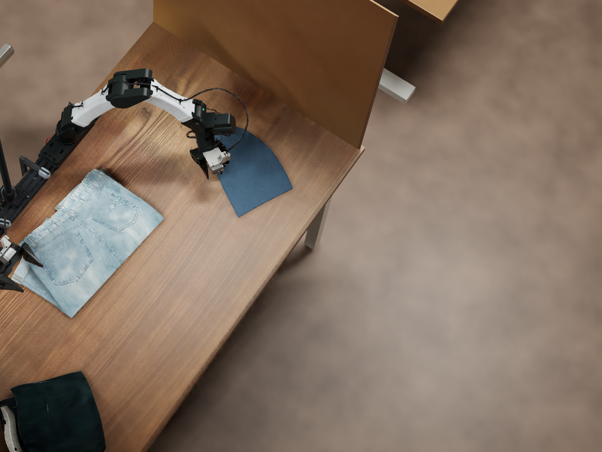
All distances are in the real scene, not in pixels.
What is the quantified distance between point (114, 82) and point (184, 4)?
0.463 metres

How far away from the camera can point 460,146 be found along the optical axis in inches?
219.78

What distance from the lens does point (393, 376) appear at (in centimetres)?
518.2

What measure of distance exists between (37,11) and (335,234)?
1455 millimetres

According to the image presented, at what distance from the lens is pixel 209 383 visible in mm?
5109

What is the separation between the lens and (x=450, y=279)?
5.355m

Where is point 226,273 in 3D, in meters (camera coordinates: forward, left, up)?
(4.483, 0.228, -0.147)

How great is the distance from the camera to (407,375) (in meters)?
5.189

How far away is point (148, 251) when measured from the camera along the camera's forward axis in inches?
176.73

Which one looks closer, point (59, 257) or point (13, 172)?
point (59, 257)

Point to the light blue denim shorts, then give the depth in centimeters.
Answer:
(93, 249), 445.0 centimeters

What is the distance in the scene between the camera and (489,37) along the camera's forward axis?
5.794 metres

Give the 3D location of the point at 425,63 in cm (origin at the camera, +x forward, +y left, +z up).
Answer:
(571.8, -48.9, 63.6)

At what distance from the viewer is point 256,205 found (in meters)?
4.581

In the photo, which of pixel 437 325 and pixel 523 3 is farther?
pixel 523 3

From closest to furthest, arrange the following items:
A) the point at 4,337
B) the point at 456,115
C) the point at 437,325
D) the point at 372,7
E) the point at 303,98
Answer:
the point at 372,7, the point at 4,337, the point at 303,98, the point at 437,325, the point at 456,115

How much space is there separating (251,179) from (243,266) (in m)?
0.296

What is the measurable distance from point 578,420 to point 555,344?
290mm
